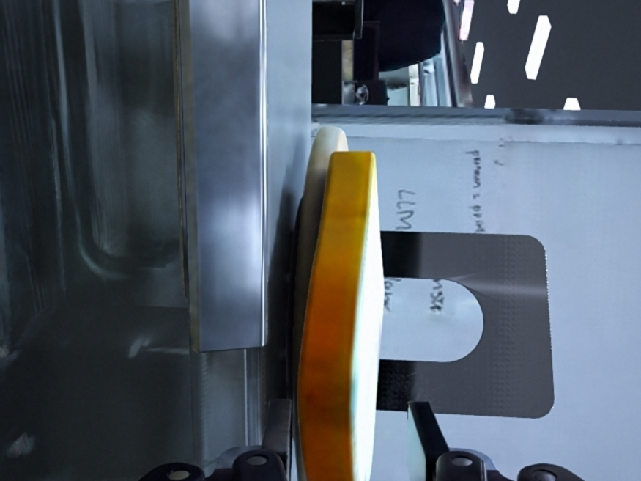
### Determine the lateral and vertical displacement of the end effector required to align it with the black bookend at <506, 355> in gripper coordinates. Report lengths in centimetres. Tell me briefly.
Move 11.4 cm right and 3.9 cm down.

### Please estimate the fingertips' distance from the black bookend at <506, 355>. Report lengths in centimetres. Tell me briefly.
The black bookend sits 22.7 cm from the gripper's fingertips.

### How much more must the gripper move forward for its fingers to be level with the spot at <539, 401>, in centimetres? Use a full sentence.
The approach depth from the fingertips to the spot at <539, 401> is about 18.1 cm.

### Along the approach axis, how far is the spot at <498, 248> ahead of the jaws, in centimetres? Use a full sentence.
Only counting the approach direction, the spot at <498, 248> is forward of the fingertip plane by 21.5 cm.

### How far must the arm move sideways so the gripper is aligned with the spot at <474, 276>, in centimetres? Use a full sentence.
The lateral move that lines the hand up with the spot at <474, 276> is 9.7 cm right.

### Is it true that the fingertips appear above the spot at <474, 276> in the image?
No.

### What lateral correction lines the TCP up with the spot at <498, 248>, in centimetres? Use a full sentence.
The lateral shift required before the jaws line up with the spot at <498, 248> is 11.5 cm right.

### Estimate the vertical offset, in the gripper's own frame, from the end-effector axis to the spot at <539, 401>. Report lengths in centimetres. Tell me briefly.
It's 6.6 cm down.

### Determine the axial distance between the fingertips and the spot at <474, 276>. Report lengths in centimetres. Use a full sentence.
The forward offset of the spot at <474, 276> from the gripper's fingertips along the tool axis is 21.0 cm.

